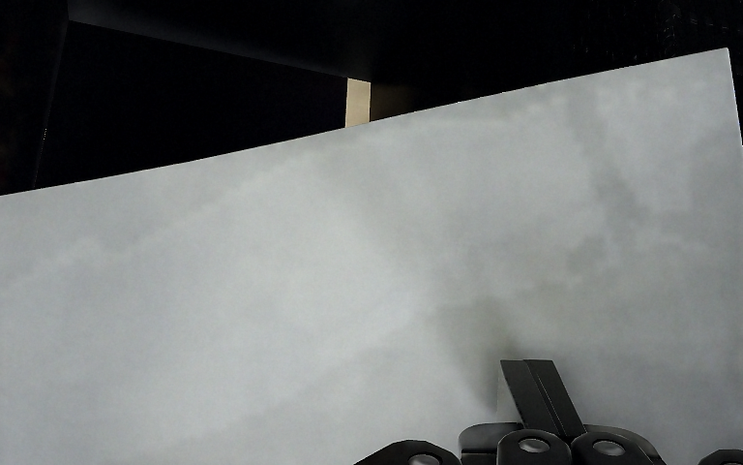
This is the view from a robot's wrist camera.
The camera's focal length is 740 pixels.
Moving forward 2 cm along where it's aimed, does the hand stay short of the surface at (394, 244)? Yes.
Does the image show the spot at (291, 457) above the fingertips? No.
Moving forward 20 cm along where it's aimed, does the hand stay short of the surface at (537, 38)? Yes.
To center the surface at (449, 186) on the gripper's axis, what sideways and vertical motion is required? 1.5 cm left, 4.2 cm up.
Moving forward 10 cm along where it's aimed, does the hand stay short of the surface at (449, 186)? No.
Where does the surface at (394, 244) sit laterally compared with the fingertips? 3.0 cm left.
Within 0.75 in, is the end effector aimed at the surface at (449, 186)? No.
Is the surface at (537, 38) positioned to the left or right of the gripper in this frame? Right.
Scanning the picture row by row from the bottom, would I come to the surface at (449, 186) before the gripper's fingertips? No.
